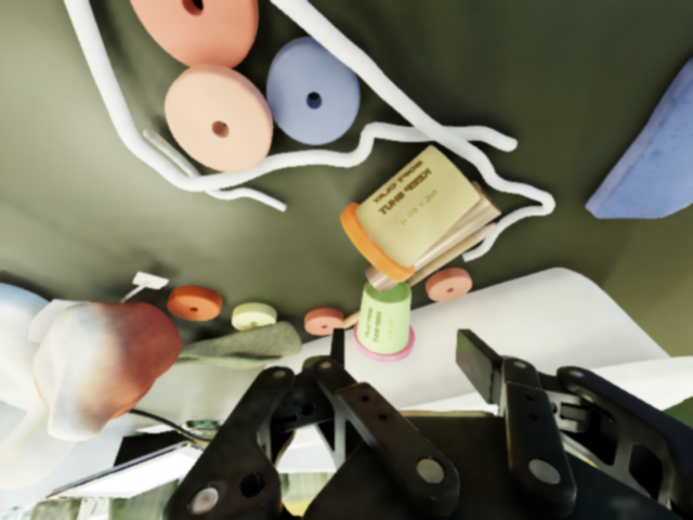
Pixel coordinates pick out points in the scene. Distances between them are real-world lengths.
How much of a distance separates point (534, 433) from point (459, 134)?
11.9 cm

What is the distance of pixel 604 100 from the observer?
0.427ft

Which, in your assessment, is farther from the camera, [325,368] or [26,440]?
[26,440]

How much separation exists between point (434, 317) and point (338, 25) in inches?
8.30

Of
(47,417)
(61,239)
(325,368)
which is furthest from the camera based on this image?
(47,417)

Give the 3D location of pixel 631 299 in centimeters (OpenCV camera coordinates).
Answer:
(32.4, 4.5, 30.6)

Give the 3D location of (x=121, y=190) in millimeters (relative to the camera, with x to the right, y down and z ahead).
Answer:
(-116, -36, 139)

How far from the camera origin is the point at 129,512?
1.319 metres

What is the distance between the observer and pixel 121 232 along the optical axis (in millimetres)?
159

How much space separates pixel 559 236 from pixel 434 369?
14.0cm

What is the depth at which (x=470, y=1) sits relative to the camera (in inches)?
3.85

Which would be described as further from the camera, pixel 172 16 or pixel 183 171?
pixel 183 171

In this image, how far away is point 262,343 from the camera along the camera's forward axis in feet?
0.768

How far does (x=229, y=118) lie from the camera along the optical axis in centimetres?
9.9

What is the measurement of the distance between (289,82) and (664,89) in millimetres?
177

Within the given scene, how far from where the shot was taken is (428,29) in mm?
103

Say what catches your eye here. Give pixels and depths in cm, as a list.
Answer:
- white cord (76, 12): 8.3 cm
- light green toy (383, 337): 20.1 cm
- red disc (324, 315): 24.1 cm

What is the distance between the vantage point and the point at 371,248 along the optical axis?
12.6 cm
